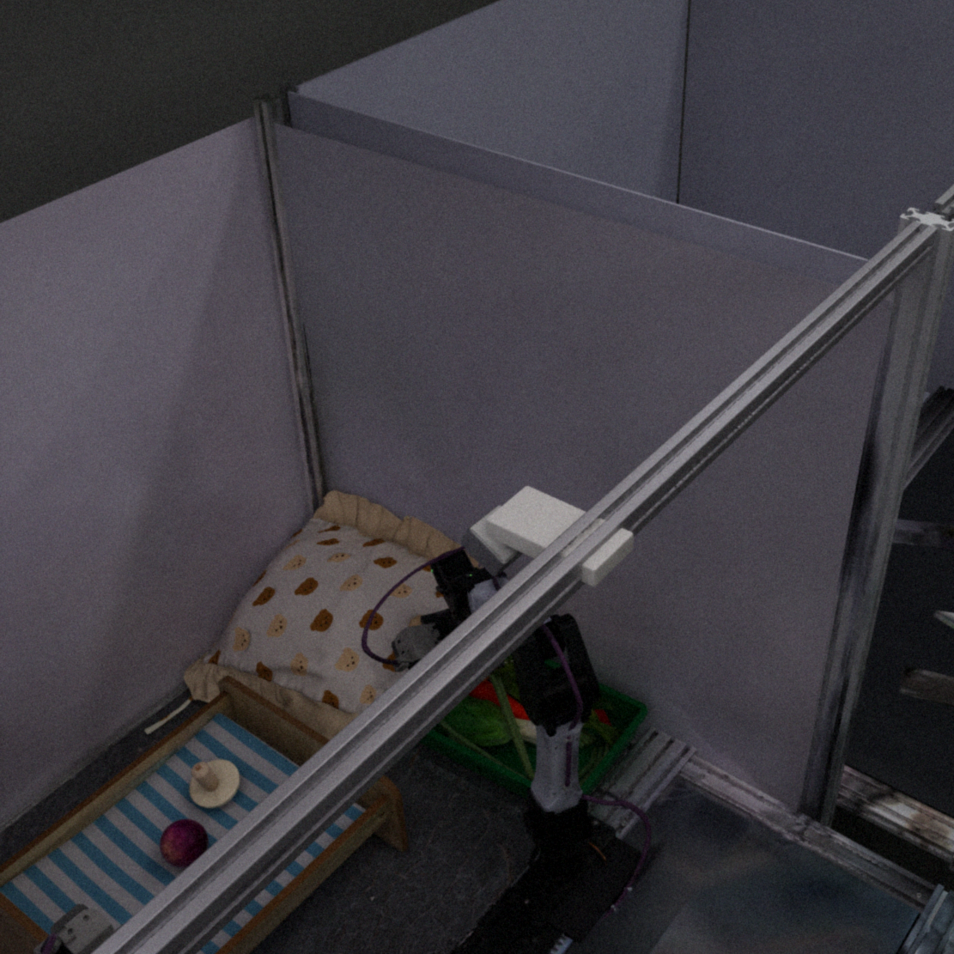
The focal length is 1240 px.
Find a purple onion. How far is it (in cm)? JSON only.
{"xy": [174, 851], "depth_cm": 175.1}
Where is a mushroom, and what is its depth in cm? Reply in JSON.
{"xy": [219, 782], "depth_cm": 186.6}
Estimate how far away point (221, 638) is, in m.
2.216
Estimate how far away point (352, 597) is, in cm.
209.3
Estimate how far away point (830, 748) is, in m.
1.903
